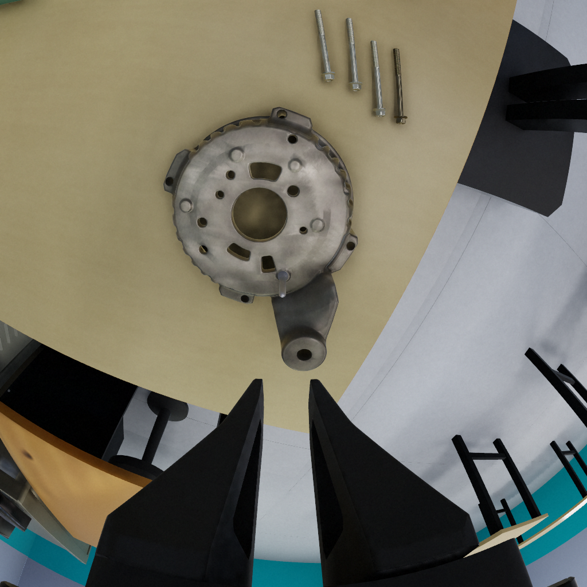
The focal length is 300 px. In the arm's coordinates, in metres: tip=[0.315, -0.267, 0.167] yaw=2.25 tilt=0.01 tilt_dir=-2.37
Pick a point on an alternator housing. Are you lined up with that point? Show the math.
Alternator housing: pixel (298, 283)
Going straight down, the gripper lands at: (286, 281)
Gap right in the image: about 0.008 m
Gap up in the image: about -0.001 m
Image right, in the arm's axes = (cos(yaw), sin(yaw)) = (cos(2.25), sin(2.25)) = (-0.628, 0.778)
Image up, in the arm's axes = (-sin(yaw), cos(yaw)) = (-0.778, -0.628)
Move = gap right * image right + gap up * image up = 0.008 * (-0.628, 0.778) + (-0.001) * (-0.778, -0.628) = (-0.004, 0.007) m
New position = tip + move = (0.315, -0.267) + (-0.004, 0.007) = (0.311, -0.260) m
Distance to move = sqrt((-0.004)^2 + 0.007^2) = 0.008 m
Lined up (within 0.02 m)? 0.008 < 0.02, so yes
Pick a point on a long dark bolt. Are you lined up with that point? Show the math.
Long dark bolt: pixel (399, 89)
Going straight down, the gripper lands at: (286, 281)
Gap right in the image: about 0.080 m
Gap up in the image: about 0.142 m
Image right, in the arm's axes = (cos(yaw), sin(yaw)) = (cos(2.25), sin(2.25)) = (-0.628, 0.778)
Image up, in the arm's axes = (-sin(yaw), cos(yaw)) = (-0.778, -0.628)
Move = gap right * image right + gap up * image up = 0.080 * (-0.628, 0.778) + 0.142 * (-0.778, -0.628) = (-0.161, -0.027) m
New position = tip + move = (0.315, -0.267) + (-0.161, -0.027) = (0.154, -0.294) m
Distance to move = sqrt((-0.161)^2 + (-0.027)^2) = 0.163 m
Lined up (within 0.02 m)? 0.163 >= 0.02, so no
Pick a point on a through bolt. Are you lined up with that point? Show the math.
Through bolt: pixel (319, 17)
Going straight down, the gripper lands at: (286, 281)
Gap right in the image: about 0.019 m
Gap up in the image: about 0.197 m
Image right, in the arm's axes = (cos(yaw), sin(yaw)) = (cos(2.25), sin(2.25)) = (-0.628, 0.778)
Image up, in the arm's axes = (-sin(yaw), cos(yaw)) = (-0.778, -0.628)
Move = gap right * image right + gap up * image up = 0.019 * (-0.628, 0.778) + 0.197 * (-0.778, -0.628) = (-0.165, -0.109) m
New position = tip + move = (0.315, -0.267) + (-0.165, -0.109) = (0.150, -0.376) m
Distance to move = sqrt((-0.165)^2 + (-0.109)^2) = 0.198 m
Lined up (within 0.02 m)? 0.198 >= 0.02, so no
